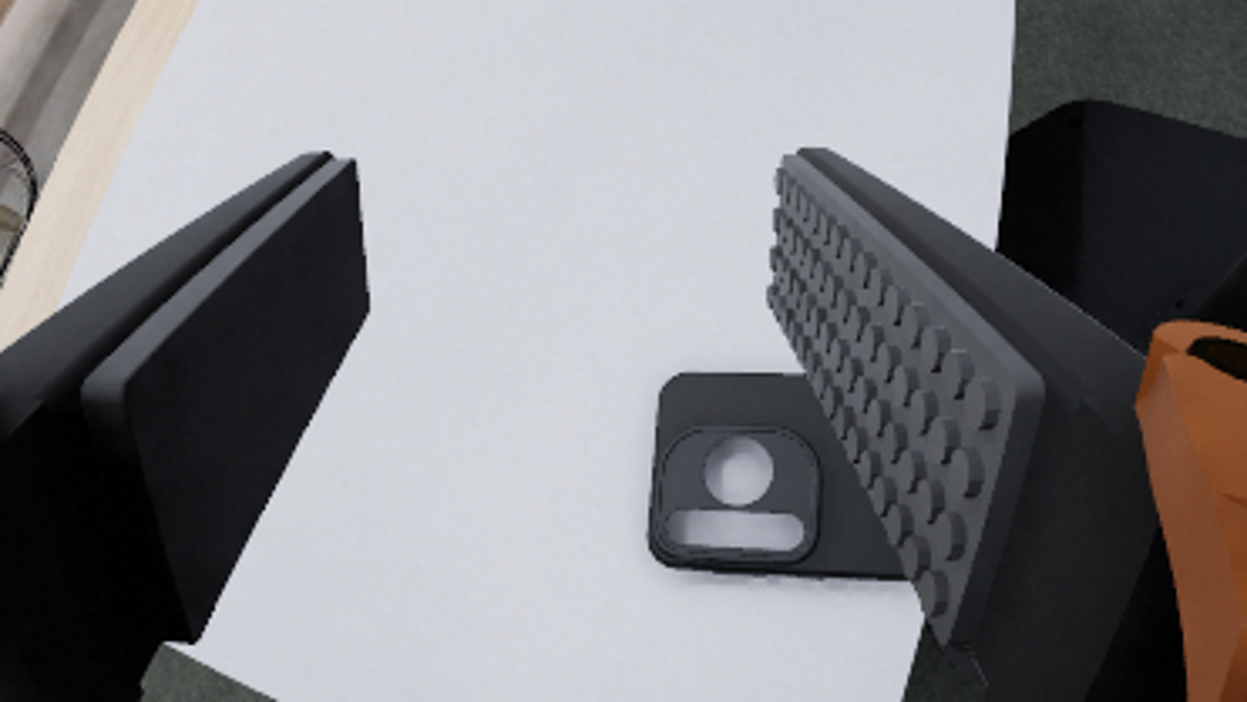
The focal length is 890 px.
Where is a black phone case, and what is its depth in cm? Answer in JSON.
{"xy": [717, 411], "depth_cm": 33.9}
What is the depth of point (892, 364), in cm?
6.4
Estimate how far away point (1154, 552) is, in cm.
3.4
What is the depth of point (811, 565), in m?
0.313
